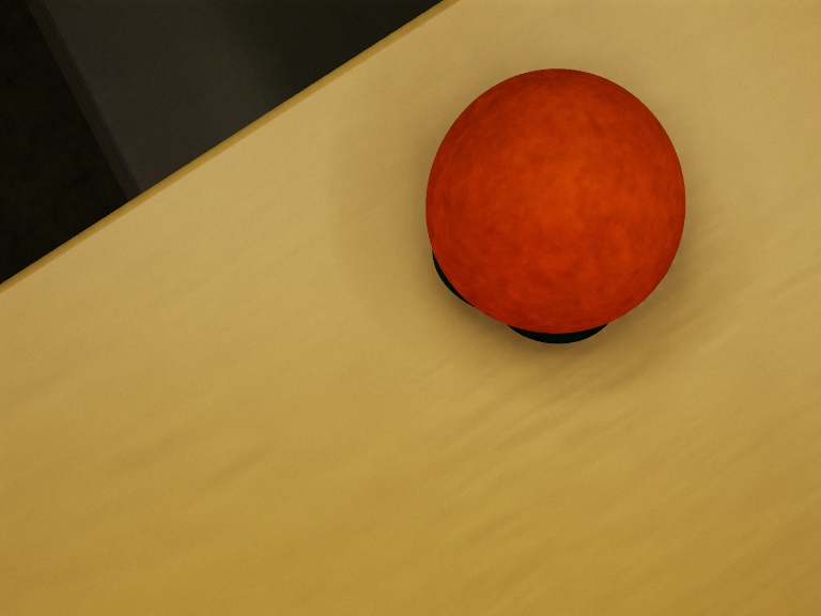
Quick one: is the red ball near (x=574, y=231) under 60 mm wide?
Yes
